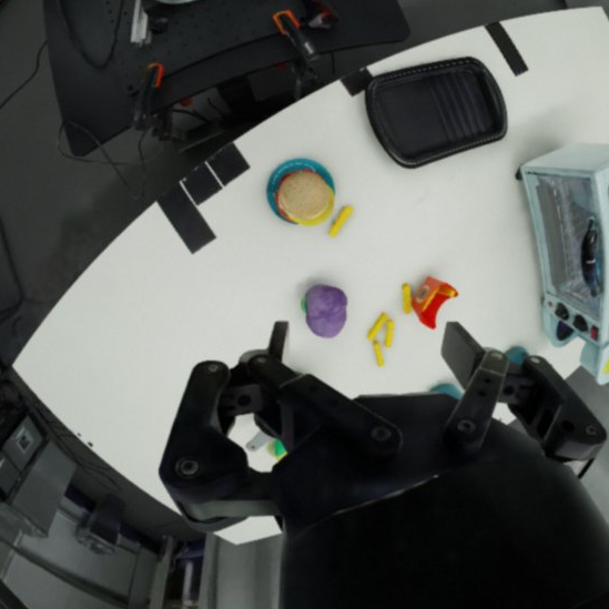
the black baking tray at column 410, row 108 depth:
39.3 centimeters
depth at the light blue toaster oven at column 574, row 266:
38.1 centimeters
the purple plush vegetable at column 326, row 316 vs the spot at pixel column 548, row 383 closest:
the spot at pixel column 548, row 383
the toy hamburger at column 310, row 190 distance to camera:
37.5 centimeters
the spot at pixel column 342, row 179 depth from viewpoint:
43.8 centimeters
